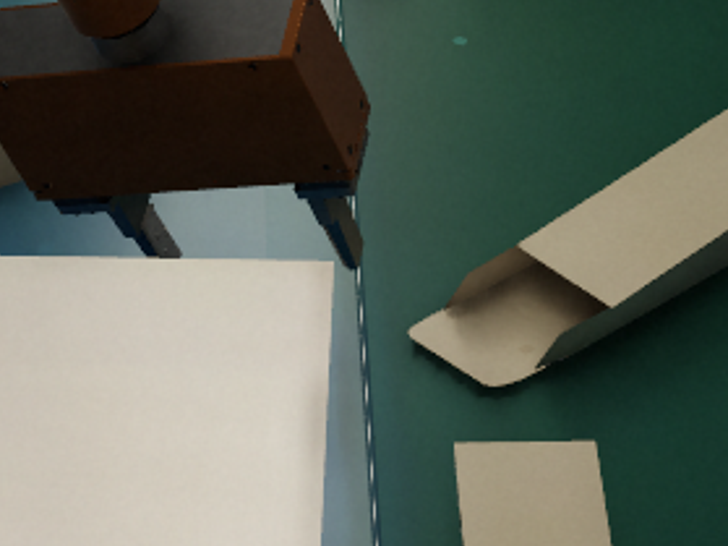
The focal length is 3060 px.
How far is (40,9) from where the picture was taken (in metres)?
1.349

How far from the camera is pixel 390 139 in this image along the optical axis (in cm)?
168.9

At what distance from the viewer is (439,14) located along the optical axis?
5.863 feet

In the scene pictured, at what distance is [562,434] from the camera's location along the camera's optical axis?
1.501 meters

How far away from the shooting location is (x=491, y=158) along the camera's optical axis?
1.678 meters

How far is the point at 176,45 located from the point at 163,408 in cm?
21.4

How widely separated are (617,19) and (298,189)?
0.478 meters

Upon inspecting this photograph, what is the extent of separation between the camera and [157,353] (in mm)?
1176

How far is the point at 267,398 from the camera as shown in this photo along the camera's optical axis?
3.798 feet

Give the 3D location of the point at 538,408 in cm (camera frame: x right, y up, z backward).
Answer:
(8.7, -6.7, -151.6)

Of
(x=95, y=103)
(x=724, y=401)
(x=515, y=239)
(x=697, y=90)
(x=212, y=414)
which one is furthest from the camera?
(x=697, y=90)

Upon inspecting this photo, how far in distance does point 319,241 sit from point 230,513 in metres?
0.507

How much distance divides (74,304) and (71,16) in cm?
15.2

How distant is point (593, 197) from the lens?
158.2 centimetres

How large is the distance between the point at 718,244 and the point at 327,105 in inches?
12.91

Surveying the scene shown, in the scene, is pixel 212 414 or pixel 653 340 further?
pixel 653 340

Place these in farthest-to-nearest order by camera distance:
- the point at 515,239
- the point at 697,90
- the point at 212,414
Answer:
1. the point at 697,90
2. the point at 515,239
3. the point at 212,414

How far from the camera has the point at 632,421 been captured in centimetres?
151.0

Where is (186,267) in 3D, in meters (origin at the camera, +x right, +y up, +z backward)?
(-0.070, 0.002, -1.218)

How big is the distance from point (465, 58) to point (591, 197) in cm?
19.9

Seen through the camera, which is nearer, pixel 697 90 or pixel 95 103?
pixel 95 103

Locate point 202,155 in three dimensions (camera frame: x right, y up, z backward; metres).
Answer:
(-0.071, 0.052, -1.346)
